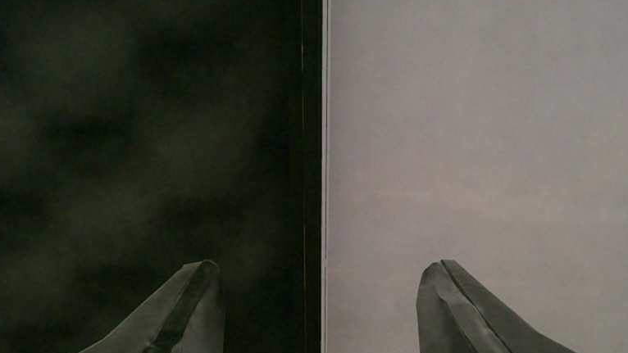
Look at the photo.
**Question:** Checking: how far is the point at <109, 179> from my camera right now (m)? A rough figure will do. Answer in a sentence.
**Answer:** Looking through the camera, the point at <109, 179> is about 0.16 m away.

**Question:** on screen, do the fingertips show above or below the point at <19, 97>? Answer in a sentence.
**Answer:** In the photo, the fingertips are below the point at <19, 97>.

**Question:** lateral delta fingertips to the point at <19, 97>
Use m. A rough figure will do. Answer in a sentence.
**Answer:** Lining my fingers up with the point at <19, 97> takes a sideways move of 0.04 m left.

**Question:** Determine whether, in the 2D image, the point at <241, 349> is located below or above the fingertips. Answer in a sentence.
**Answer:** In the 2D image, the point at <241, 349> is below the fingertips.

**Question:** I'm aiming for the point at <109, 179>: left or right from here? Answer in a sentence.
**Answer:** Relative to my fingers, the point at <109, 179> is on my left.

